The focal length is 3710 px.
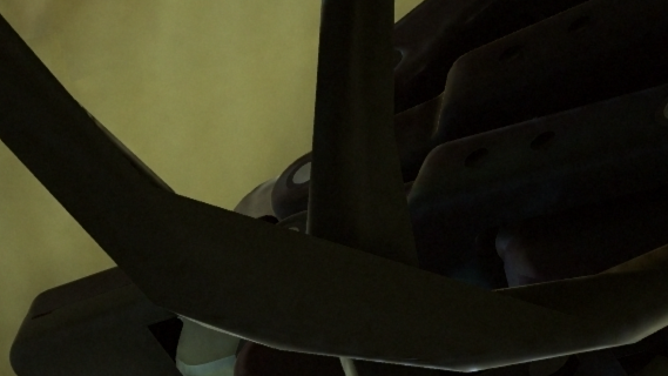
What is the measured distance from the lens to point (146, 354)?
1.463ft

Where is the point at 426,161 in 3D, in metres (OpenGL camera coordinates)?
(0.010, 0.003, -0.415)

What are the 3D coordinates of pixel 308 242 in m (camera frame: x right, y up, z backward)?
(-0.002, -0.003, -0.222)

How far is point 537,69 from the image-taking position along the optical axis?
417 millimetres

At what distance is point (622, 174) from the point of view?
0.40 m

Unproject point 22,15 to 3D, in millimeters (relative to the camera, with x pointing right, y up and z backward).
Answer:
(-47, 26, -565)

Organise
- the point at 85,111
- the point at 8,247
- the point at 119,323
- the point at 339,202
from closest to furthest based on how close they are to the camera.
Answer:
the point at 85,111, the point at 339,202, the point at 119,323, the point at 8,247

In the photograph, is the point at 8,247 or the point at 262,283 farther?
the point at 8,247

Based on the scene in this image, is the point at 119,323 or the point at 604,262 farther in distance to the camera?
the point at 119,323

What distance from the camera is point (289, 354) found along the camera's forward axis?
40.8 centimetres

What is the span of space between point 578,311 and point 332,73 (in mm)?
27

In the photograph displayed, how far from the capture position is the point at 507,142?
408mm

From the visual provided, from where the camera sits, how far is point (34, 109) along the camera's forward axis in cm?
21.7

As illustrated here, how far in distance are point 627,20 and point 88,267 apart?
0.495 ft

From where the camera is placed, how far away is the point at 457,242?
1.346ft

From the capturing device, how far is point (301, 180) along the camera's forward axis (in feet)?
1.43

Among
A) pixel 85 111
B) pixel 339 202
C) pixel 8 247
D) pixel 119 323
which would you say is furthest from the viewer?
pixel 8 247

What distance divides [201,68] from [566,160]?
16.7 cm

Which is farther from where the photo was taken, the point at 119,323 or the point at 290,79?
the point at 290,79

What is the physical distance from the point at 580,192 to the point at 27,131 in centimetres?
18.7

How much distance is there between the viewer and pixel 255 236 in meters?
0.22

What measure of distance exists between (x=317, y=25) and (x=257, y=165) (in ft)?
0.08
